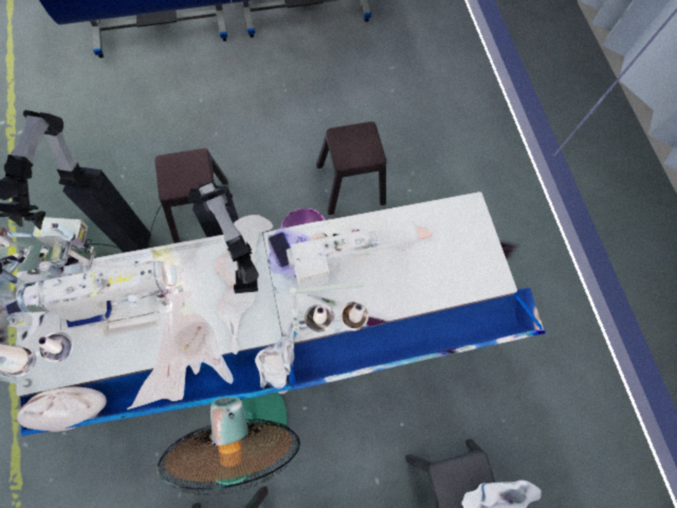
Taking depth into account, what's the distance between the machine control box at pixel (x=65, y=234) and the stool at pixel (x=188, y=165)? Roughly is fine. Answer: My estimate is 0.9 m.
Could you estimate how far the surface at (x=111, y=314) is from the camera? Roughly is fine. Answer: Depth: 2.1 m.
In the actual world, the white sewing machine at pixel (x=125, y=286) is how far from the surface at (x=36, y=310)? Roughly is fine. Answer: About 0.3 m.
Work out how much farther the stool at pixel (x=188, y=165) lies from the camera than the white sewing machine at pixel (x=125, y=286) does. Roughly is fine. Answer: Looks like 0.8 m.
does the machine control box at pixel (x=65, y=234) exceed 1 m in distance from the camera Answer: yes
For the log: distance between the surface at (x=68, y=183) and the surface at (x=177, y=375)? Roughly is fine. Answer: My estimate is 1.1 m.
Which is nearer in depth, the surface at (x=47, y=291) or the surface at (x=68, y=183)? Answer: It looks like the surface at (x=47, y=291) is nearer.
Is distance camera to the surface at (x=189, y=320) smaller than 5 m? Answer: yes
